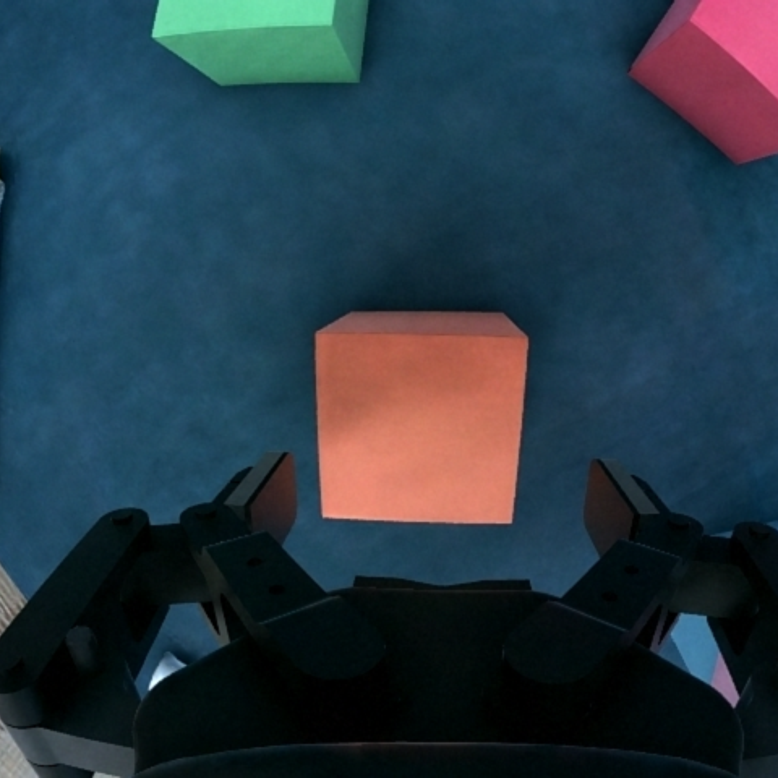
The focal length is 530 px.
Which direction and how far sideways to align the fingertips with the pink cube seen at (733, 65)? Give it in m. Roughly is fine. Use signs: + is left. -0.11
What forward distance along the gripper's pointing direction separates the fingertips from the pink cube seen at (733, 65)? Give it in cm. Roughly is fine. 4
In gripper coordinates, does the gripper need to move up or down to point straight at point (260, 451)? down
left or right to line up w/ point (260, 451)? left
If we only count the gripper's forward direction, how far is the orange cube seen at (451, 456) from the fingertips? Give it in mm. 30
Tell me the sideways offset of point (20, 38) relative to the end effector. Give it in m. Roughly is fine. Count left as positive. 0.25
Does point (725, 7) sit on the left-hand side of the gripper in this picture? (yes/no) No
